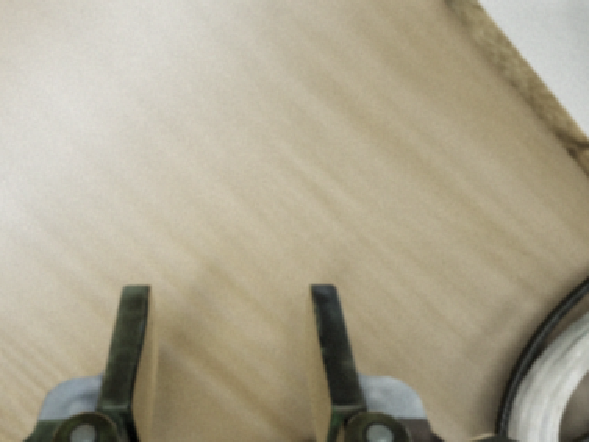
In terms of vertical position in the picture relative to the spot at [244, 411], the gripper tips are further up.
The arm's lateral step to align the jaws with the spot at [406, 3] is 7 cm right.
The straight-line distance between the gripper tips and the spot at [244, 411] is 9 cm.
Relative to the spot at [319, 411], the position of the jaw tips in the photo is higher.
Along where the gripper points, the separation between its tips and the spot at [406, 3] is 12 cm.
